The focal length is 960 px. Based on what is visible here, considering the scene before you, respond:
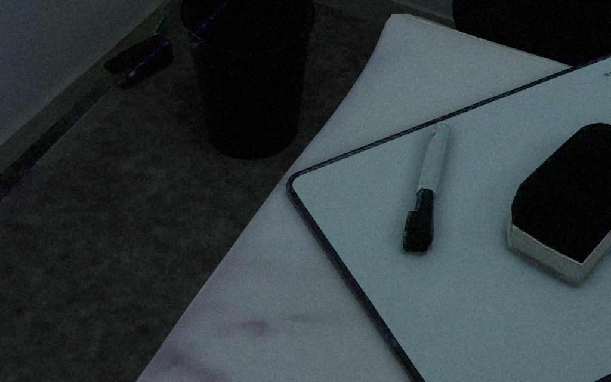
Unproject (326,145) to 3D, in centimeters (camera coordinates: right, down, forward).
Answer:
(1.5, -3.2, 67.6)

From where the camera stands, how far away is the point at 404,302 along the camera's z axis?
57.6 cm

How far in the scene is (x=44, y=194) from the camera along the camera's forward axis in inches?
63.33

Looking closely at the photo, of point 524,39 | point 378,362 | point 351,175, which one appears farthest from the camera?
point 524,39

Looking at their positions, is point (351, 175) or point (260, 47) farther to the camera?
point (260, 47)

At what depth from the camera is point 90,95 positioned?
68.59 inches

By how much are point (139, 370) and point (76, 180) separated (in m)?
0.407

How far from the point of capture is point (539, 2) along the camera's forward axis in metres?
1.215

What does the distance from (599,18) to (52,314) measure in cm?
88.2

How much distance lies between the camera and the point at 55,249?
1526 mm

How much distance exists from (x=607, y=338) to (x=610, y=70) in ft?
0.814

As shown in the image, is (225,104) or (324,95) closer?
(225,104)

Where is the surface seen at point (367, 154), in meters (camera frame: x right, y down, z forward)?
(0.043, -0.025, 0.663)

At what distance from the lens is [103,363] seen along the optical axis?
1381 mm

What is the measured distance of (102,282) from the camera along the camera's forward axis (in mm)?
1482

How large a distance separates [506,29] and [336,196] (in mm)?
623

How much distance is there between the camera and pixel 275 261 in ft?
1.983
